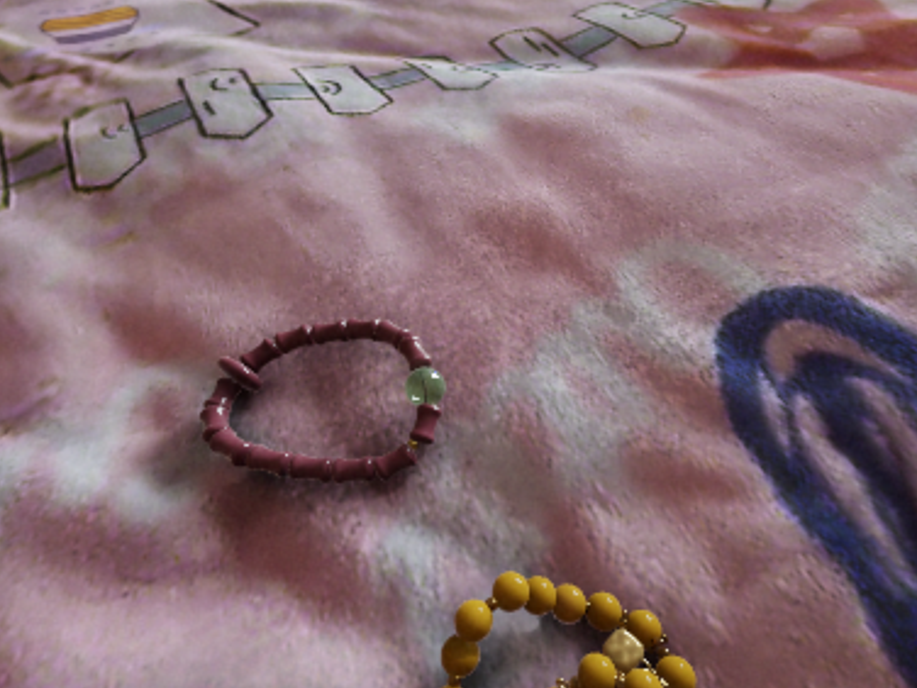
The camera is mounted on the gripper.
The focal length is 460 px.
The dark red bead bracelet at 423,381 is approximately 7 centimetres in width.
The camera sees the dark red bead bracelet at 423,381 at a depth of 13 centimetres.
